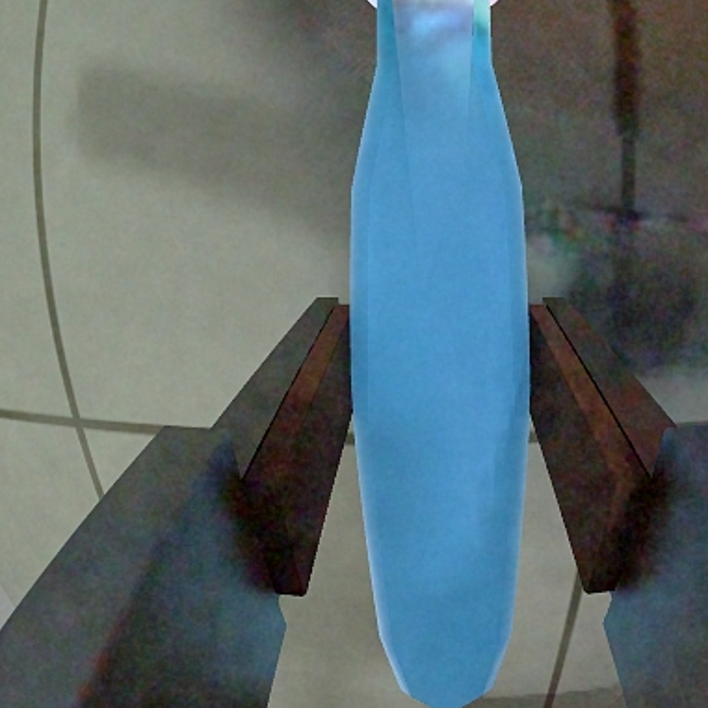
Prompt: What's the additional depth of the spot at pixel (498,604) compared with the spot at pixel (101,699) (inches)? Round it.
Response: 3

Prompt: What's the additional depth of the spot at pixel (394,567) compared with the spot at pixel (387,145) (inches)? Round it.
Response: 1

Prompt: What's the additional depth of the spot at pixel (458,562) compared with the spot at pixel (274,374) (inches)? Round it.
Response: 1

